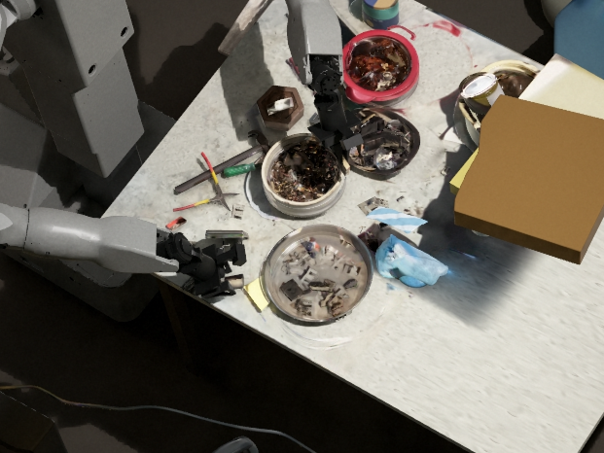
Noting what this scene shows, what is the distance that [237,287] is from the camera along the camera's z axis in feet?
14.802

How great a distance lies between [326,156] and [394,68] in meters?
0.277

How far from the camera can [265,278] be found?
4511 mm

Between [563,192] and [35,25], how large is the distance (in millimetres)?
1209

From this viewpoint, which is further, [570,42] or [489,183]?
[570,42]

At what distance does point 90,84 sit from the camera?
4.722 m

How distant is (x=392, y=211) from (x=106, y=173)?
0.857 meters

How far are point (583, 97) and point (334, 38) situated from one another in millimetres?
583

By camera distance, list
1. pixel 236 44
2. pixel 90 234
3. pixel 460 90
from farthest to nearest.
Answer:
1. pixel 236 44
2. pixel 460 90
3. pixel 90 234

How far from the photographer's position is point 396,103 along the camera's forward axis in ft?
15.512

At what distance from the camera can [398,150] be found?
183.34 inches

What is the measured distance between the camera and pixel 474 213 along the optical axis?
433.4 cm

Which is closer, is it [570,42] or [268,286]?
[268,286]

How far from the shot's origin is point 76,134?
486.1 centimetres

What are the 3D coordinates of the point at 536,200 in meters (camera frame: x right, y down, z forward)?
(0.499, -0.055, 4.335)

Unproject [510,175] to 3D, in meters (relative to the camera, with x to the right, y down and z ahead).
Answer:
(0.446, -0.110, 4.372)

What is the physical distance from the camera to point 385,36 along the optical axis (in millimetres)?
4749
